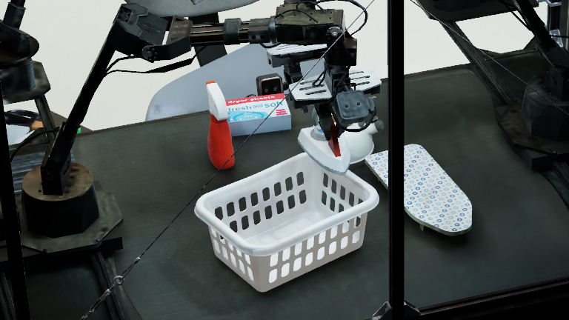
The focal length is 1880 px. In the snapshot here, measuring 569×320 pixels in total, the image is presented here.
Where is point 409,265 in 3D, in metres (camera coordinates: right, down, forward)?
(0.213, 0.180, 3.210)

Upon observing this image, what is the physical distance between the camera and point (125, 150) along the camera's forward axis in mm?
3540

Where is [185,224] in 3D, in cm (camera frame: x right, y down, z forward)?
(-17.5, 11.4, 333.3)

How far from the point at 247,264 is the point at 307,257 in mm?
138

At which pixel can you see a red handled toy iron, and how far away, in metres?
(338, 155), 3.165 metres

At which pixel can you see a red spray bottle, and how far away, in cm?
(219, 141), 344.4 cm

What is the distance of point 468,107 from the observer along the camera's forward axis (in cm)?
362.5

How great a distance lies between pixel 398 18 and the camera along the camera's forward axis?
9.034 ft

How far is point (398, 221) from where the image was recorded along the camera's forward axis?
9.698ft

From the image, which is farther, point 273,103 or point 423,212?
point 273,103

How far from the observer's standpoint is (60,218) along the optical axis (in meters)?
3.216

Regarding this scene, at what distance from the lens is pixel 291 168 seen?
3.289 metres

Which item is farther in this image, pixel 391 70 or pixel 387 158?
pixel 387 158

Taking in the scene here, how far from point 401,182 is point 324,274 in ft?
1.143

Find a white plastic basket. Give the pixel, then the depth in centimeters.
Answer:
(297,246), 325.6 centimeters

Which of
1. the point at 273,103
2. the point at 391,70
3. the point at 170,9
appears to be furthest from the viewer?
the point at 170,9

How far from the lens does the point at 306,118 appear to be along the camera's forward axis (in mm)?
3609

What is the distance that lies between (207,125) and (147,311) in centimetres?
57.6

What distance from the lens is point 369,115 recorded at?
361.3 centimetres

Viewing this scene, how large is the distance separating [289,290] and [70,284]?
14.70 inches
